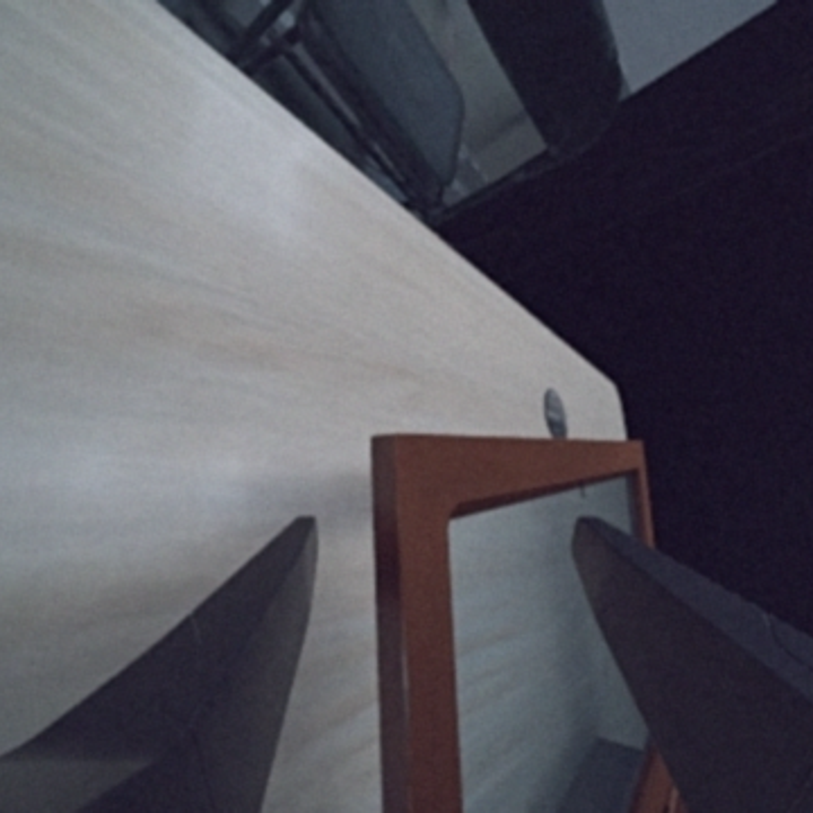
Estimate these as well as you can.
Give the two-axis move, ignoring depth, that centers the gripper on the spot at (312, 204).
Needs 4.5 centimeters to the left and 7.8 centimeters up to point at the spot at (312, 204).

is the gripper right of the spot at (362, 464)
Yes.

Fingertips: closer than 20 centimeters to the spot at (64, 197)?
Yes.

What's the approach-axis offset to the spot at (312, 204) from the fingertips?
About 12.0 centimeters along the axis.

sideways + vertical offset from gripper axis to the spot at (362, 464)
To line the gripper up with the spot at (362, 464) in its own frame, it should move 2.3 centimeters to the left and 2.2 centimeters down.

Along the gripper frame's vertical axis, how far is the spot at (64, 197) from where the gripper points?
For the arm to point straight at the spot at (64, 197), its up/down shift in the tool frame is 7.4 centimeters up.

